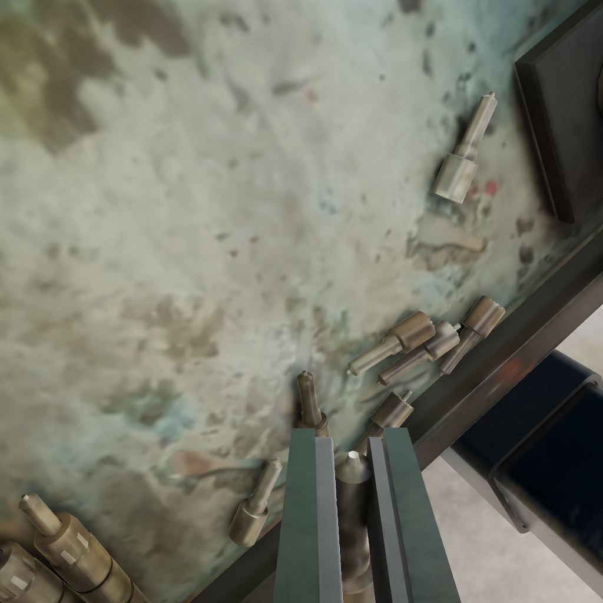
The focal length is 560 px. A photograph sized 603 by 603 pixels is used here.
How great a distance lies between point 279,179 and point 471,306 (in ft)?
0.431

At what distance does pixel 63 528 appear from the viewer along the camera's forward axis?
210 mm

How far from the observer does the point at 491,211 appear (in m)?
0.262

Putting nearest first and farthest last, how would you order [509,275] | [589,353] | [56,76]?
1. [56,76]
2. [509,275]
3. [589,353]

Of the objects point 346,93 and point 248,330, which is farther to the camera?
point 248,330

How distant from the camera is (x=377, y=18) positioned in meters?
0.196

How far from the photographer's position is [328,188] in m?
0.216

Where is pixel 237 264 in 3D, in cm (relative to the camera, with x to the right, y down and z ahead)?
(-2.4, -1.4, 21.1)

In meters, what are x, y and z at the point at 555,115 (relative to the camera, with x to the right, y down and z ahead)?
(0.109, -0.080, 0.241)

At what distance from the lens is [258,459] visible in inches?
10.19

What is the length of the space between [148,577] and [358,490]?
20.9 cm

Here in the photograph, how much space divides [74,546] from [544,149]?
0.258 m

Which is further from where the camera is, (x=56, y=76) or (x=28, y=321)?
(x=28, y=321)

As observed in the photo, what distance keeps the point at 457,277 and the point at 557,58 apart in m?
0.102

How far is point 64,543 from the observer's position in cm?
20.8

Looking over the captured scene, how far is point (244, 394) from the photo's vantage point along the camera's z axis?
9.41 inches

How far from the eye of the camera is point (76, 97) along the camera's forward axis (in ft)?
0.537
